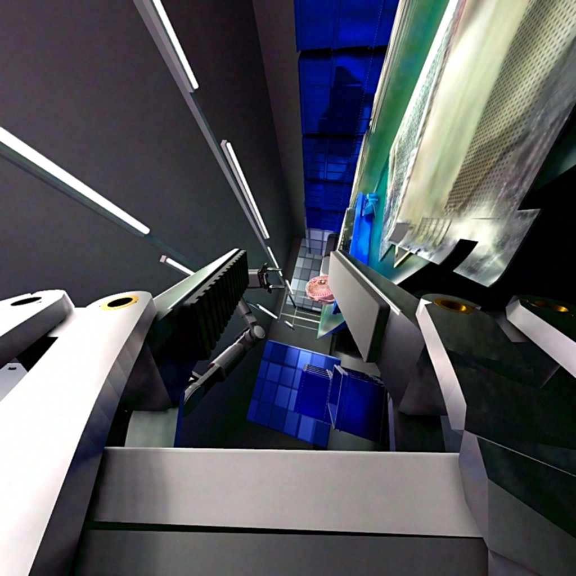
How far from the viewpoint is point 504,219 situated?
0.09 meters

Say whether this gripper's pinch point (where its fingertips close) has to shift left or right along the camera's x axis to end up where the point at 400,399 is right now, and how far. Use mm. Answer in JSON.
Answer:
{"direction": "right", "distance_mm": 26}

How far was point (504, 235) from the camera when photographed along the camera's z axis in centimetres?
9.0

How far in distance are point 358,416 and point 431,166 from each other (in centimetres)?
148.9

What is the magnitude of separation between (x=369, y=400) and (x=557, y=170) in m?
1.51

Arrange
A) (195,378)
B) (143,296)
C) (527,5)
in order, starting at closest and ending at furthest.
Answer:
1. (143,296)
2. (527,5)
3. (195,378)

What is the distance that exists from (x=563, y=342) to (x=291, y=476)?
0.146 ft

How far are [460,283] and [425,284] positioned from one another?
133.6 cm

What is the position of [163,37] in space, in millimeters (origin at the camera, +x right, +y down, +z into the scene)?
(-544, -1099, 793)

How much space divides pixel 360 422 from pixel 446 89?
156.1cm

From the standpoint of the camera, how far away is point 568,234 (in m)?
0.68

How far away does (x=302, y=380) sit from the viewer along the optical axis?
1.85 metres

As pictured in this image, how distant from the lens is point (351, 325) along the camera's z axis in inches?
2.67

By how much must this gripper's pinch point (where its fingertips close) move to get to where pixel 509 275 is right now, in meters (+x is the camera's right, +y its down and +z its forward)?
(1.055, -0.047, 0.750)

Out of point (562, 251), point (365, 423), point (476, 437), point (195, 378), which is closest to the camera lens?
point (476, 437)

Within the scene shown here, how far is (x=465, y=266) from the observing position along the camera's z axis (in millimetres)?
109

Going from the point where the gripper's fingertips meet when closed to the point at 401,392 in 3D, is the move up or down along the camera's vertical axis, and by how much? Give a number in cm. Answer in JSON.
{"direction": "down", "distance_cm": 3.8}

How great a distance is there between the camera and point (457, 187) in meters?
0.14

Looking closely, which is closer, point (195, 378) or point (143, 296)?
point (143, 296)

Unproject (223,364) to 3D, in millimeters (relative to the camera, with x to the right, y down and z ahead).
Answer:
(-235, 279, 661)

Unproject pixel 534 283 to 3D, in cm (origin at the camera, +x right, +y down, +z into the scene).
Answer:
(102.6, -2.0, 75.2)

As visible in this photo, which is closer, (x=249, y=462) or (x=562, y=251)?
(x=249, y=462)

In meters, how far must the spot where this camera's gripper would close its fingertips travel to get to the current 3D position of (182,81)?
1.45

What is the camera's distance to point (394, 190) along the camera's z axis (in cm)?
32.4

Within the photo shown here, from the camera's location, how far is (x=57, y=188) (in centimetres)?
52.8

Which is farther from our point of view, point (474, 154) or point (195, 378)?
point (195, 378)

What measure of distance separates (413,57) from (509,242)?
0.60 m
